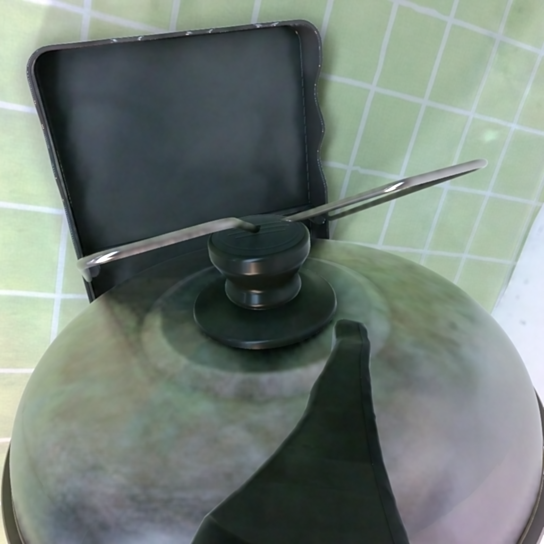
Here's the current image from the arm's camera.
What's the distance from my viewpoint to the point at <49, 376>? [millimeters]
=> 193
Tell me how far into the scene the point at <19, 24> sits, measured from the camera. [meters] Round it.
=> 0.23
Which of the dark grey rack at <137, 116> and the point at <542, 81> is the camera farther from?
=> point at <542, 81>
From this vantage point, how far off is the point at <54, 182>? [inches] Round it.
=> 10
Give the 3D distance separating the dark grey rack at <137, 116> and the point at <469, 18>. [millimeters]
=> 204
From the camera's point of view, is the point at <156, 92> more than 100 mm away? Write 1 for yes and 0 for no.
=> 1
